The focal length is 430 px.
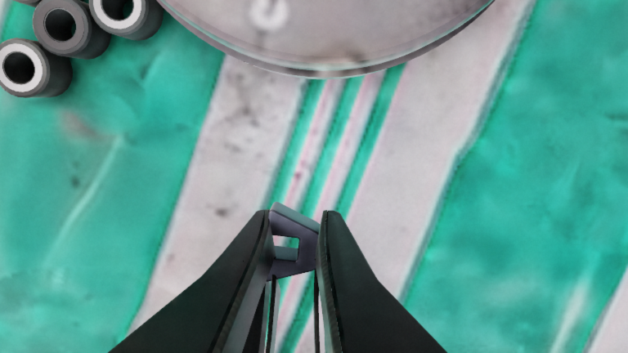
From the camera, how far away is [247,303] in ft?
0.235

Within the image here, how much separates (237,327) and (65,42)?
4.67 inches

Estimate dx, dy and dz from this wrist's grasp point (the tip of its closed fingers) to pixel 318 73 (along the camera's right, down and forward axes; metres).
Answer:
(0.006, -0.046, 0.023)

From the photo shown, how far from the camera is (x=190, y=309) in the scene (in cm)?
6.5

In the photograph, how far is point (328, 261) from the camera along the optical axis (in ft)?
0.271

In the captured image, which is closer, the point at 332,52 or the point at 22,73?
the point at 332,52

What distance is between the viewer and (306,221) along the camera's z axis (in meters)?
0.107

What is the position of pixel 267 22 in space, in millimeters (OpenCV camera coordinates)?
(-12, -41, 115)

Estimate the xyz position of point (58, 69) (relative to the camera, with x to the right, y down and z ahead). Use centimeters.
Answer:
(-8.6, -3.6, 14.3)

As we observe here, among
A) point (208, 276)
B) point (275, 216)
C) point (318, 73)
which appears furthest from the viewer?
point (318, 73)

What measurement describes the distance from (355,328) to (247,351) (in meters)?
0.042

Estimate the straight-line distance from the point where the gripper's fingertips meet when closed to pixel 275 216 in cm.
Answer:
1.1

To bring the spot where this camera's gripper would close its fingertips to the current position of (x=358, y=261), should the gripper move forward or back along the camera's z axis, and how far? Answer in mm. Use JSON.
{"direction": "back", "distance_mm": 28}

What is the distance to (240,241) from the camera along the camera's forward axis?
8.9cm

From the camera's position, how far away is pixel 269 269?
0.308ft

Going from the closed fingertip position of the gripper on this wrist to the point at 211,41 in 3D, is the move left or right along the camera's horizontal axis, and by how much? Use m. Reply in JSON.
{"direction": "left", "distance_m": 0.027}

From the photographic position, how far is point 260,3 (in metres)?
0.114

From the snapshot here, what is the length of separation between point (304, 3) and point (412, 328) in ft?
0.288

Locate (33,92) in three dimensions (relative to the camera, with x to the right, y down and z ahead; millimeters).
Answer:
(-92, -27, 140)

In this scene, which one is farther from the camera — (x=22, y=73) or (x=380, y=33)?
(x=22, y=73)

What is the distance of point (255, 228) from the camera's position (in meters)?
0.096

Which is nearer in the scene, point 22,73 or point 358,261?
point 358,261

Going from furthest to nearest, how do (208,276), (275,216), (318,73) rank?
(318,73) → (275,216) → (208,276)

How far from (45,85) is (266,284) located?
10.1 centimetres

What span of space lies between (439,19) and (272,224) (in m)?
0.070

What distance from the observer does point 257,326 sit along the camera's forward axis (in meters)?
0.097

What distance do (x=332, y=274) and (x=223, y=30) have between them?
0.074 m
